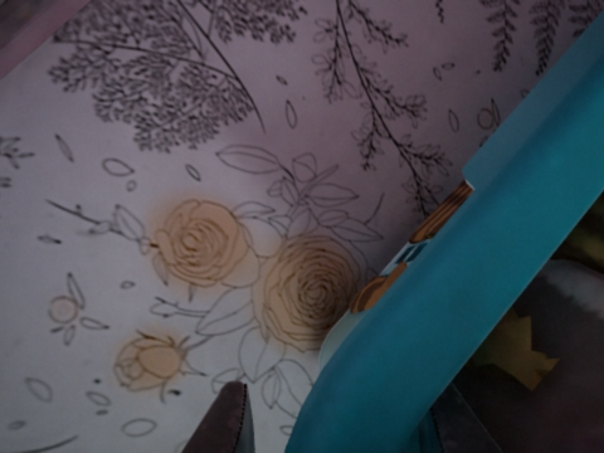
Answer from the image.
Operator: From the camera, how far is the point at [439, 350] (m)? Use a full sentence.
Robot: Seen from the camera, the point at [439, 350] lies at a depth of 0.081 m.
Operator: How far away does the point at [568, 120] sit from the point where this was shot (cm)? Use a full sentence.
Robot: Along the camera's viewing axis, the point at [568, 120] is 8.9 cm out.
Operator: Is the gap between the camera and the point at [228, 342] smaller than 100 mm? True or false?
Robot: False.
